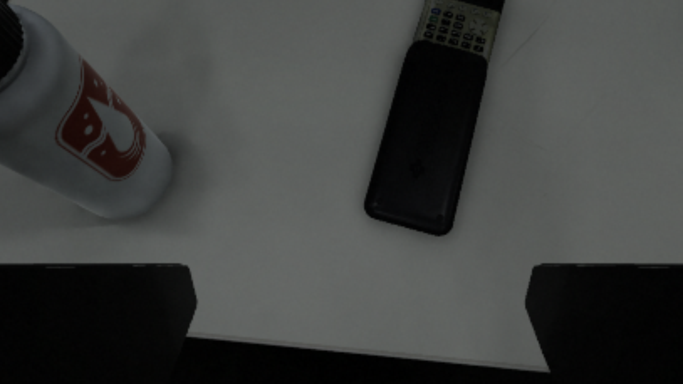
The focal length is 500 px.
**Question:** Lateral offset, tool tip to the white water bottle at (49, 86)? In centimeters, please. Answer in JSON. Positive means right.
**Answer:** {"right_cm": -18.2}

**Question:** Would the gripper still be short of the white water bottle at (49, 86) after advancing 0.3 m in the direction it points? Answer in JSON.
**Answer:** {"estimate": false}

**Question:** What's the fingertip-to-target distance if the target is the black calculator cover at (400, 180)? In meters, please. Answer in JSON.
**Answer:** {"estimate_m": 0.365}

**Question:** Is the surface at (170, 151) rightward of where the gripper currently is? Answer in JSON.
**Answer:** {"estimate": false}

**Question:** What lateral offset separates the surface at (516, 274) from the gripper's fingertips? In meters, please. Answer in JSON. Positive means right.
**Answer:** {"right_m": 0.143}

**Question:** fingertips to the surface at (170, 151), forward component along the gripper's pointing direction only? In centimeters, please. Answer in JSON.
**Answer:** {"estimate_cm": 34.8}

